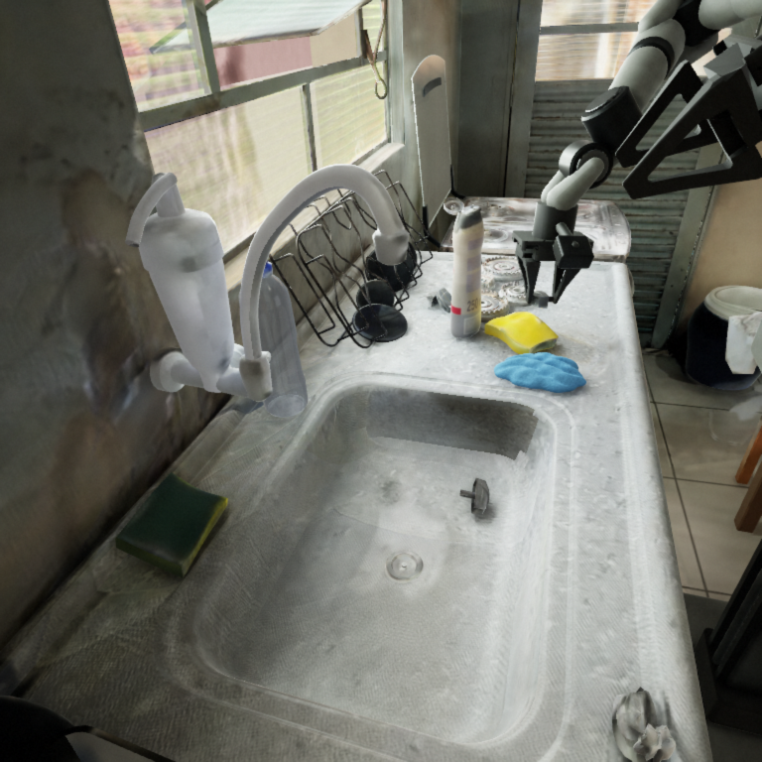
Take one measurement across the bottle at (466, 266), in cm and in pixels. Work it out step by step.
Actual span ~ 21.1 cm
Opposite edges: (463, 202), (470, 336)
Apparent span = sqrt((470 - 463)**2 + (336 - 202)**2) = 134 px
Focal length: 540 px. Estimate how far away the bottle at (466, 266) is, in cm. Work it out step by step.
Depth = focal length * actual span / apparent span = 540 * 21.1 / 134 = 85.0 cm
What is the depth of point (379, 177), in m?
1.263
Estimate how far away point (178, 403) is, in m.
0.647
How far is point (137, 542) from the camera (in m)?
0.520
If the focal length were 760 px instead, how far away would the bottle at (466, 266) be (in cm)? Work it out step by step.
Depth = focal length * actual span / apparent span = 760 * 21.1 / 134 = 119.7 cm
